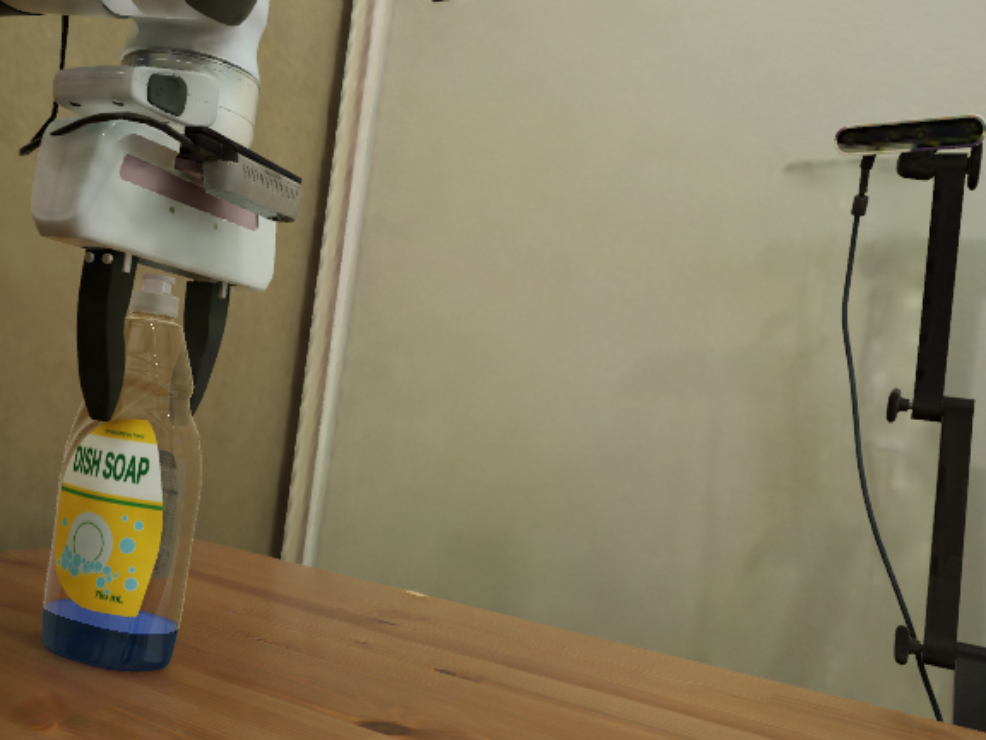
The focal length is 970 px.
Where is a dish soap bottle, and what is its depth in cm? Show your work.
Pixel: (105, 617)
Edges: (103, 668), (154, 313)
Size in the image = sqrt((154 - 103)^2 + (668 - 313)^2) = 359 px
Physical size: about 21.8 cm
Distance = focal length * physical size / size in the image = 970 * 21.8 / 359 = 58.9 cm
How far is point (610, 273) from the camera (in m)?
1.173
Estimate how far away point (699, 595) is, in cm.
108.8
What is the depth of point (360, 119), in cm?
135.3
